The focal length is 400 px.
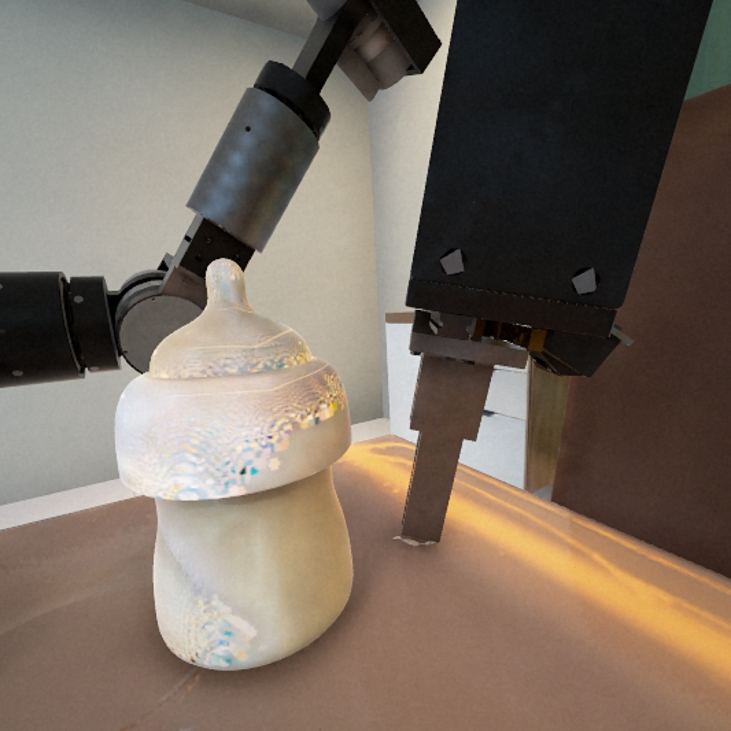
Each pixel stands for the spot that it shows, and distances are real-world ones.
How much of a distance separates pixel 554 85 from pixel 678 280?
0.25m

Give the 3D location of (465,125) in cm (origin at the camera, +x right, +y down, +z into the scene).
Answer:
(1.9, -4.6, 8.1)

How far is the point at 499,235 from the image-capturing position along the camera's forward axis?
0.273 feet

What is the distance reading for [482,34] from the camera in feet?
0.26

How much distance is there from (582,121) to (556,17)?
0.060 ft

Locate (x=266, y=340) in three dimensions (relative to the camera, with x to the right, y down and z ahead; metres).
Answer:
(-0.028, -0.006, 0.112)

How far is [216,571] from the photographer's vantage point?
10.5 cm

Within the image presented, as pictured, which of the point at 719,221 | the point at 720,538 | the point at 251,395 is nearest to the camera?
the point at 251,395

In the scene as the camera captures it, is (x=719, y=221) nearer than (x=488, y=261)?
No

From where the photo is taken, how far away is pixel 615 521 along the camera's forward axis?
0.28 meters

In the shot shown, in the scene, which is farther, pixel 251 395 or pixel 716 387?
pixel 716 387

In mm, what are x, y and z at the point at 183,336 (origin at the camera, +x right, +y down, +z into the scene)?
(-50, -8, 110)

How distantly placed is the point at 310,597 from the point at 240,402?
0.06 m

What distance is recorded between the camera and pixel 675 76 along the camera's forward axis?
0.249 feet

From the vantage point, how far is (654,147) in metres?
0.08

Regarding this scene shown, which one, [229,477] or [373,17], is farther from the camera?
[373,17]

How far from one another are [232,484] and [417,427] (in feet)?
0.26

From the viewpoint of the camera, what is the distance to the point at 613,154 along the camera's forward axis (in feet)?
0.26

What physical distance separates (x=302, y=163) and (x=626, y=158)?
397mm

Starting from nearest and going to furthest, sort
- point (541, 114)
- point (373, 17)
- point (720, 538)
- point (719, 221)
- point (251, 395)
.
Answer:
point (541, 114)
point (251, 395)
point (720, 538)
point (719, 221)
point (373, 17)

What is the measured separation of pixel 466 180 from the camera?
8.2cm

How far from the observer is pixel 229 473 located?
9.6cm

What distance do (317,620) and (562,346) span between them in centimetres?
12.1
